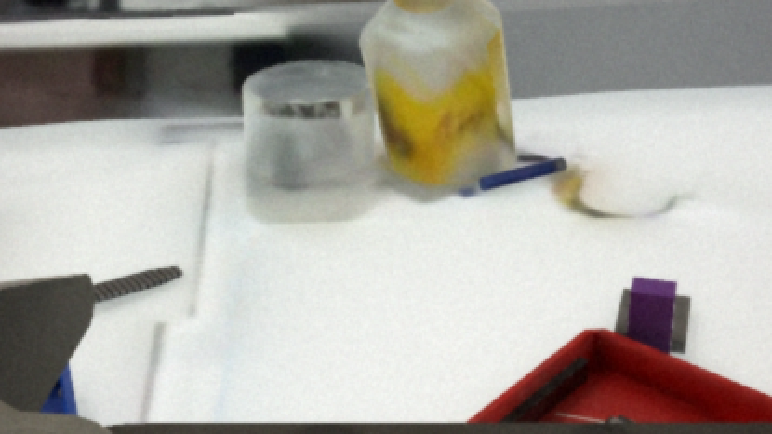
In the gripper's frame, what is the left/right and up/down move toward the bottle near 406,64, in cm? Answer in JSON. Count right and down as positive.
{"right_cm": -1.4, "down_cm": -1.2}

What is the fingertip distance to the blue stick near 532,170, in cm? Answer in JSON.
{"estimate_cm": 38.4}

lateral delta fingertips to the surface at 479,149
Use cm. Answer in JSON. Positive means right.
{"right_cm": 2.1}

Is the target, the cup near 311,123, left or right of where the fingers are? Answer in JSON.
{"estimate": "left"}

